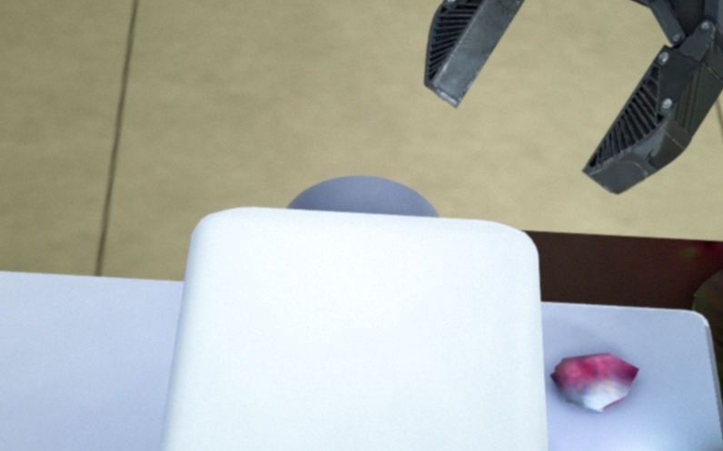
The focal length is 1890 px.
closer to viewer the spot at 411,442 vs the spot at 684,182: the spot at 411,442
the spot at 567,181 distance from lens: 95 inches
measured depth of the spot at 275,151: 96 inches
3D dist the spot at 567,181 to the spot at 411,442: 69 inches
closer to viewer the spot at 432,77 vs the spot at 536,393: the spot at 536,393
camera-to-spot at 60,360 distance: 41 inches
